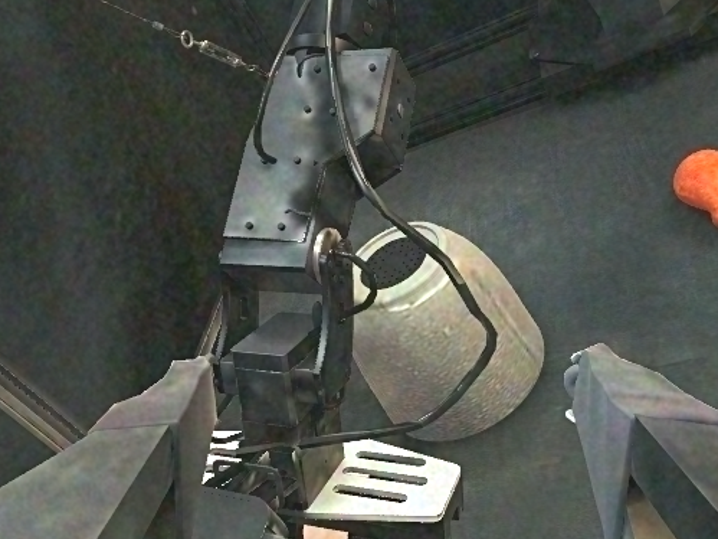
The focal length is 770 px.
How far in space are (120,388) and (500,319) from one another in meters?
0.33

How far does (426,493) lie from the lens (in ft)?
1.19

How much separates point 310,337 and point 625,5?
507mm

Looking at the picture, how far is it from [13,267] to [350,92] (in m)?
0.37

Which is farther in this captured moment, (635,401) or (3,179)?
(3,179)

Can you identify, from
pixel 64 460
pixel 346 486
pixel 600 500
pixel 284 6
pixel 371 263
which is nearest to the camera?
pixel 64 460

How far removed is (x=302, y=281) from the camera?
347mm

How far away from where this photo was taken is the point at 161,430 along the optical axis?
11.0cm

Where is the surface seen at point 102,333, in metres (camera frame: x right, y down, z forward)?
(-0.210, 0.053, 0.643)

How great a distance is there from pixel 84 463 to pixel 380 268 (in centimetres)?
40.2

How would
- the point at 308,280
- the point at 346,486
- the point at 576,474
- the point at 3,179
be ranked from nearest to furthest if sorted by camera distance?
the point at 308,280, the point at 346,486, the point at 576,474, the point at 3,179

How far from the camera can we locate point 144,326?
688 millimetres

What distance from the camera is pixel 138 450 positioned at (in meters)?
0.10

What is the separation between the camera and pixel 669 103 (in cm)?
66.4

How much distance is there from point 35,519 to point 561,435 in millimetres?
421

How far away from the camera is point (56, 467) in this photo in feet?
0.33

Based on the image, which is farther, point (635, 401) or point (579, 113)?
point (579, 113)

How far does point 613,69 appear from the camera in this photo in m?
0.71

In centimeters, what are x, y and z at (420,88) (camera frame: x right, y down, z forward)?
(7.6, -21.9, 93.9)

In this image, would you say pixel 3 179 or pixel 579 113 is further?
pixel 579 113

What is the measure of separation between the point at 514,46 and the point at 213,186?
1.252ft

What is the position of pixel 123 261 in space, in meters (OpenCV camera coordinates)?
(-0.207, -0.007, 0.689)

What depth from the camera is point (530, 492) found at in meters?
0.45
